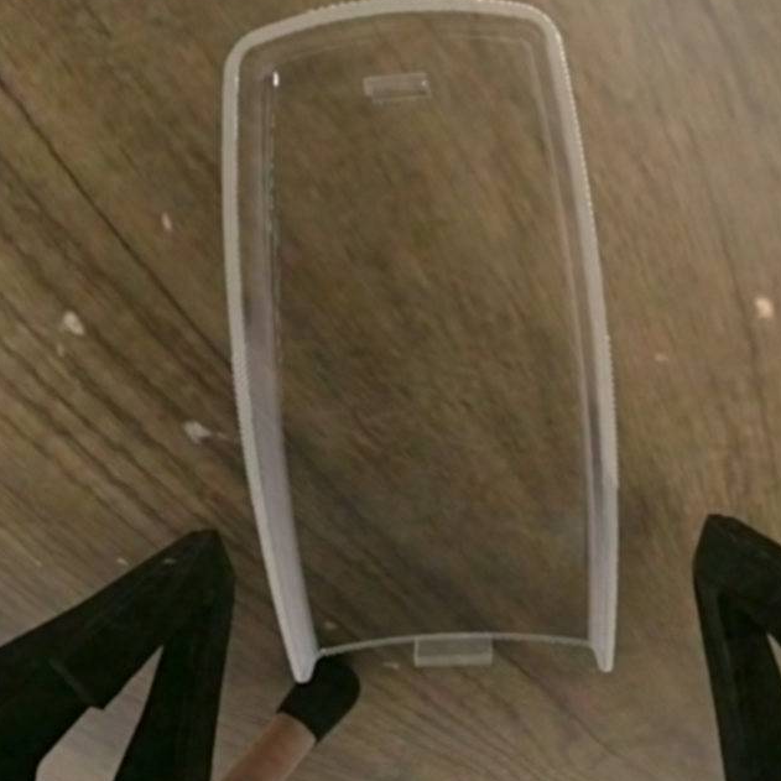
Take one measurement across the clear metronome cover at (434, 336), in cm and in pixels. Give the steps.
Actual size ≈ 5.1 cm
Edge pixels: (232, 350), (606, 325)
Size in pixels = √((606 - 232)² + (350 - 325)²) = 375 px
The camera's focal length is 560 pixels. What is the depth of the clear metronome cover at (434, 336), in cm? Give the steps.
Distance from the camera = focal length × actual size / size in pixels = 560 × 5.1 / 375 = 7.6 cm
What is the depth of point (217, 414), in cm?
10.1
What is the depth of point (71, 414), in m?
0.101
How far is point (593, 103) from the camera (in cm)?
6.9
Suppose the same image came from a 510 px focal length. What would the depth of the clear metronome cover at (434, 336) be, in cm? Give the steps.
Distance from the camera = focal length × actual size / size in pixels = 510 × 5.1 / 375 = 6.9 cm
